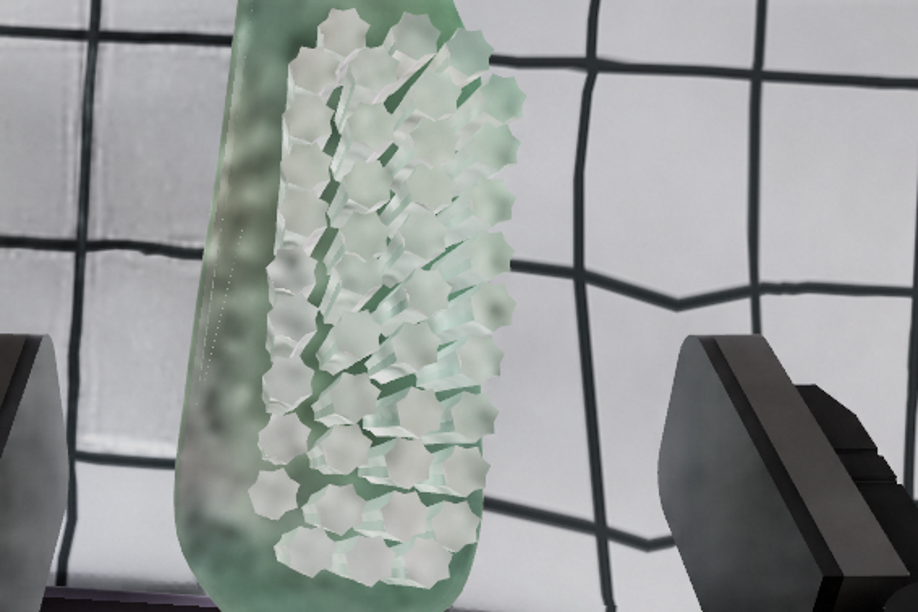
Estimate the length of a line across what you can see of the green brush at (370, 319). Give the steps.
Physical size ≈ 3.3 cm
Opposite edges: (197, 295), (492, 336)
Size in pixels = sqrt((492 - 197)^2 + (336 - 295)^2) = 298 px
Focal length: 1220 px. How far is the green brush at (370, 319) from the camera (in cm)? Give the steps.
Depth = focal length * physical size / size in pixels = 1220 * 3.3 / 298 = 13.5 cm
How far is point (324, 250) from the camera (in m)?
0.14
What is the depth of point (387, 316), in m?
0.13
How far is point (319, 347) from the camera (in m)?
0.14
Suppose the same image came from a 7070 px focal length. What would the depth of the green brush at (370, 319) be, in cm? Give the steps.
Depth = focal length * physical size / size in pixels = 7070 * 3.3 / 298 = 78.3 cm
